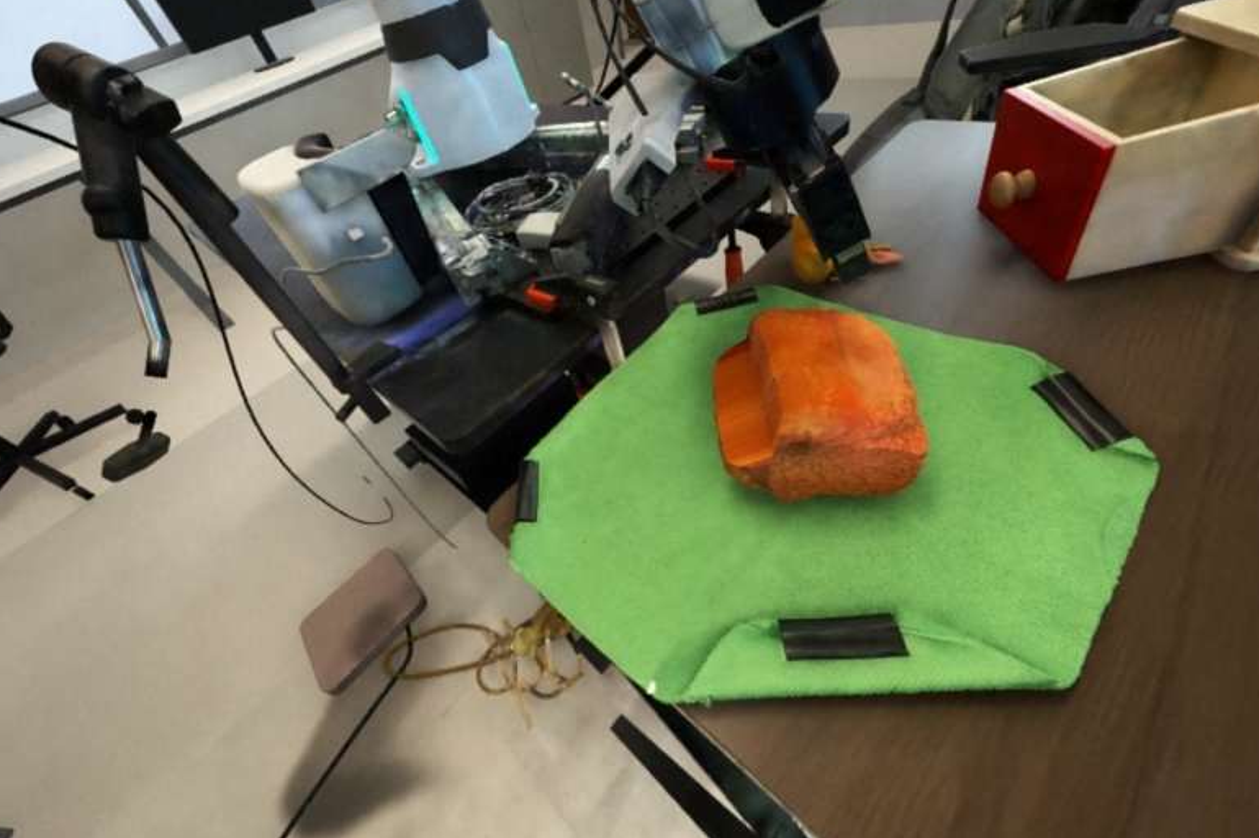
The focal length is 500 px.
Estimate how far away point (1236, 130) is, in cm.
27.2
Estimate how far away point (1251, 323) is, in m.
0.289
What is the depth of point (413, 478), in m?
1.368
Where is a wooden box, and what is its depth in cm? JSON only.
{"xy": [1105, 167], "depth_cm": 28.7}
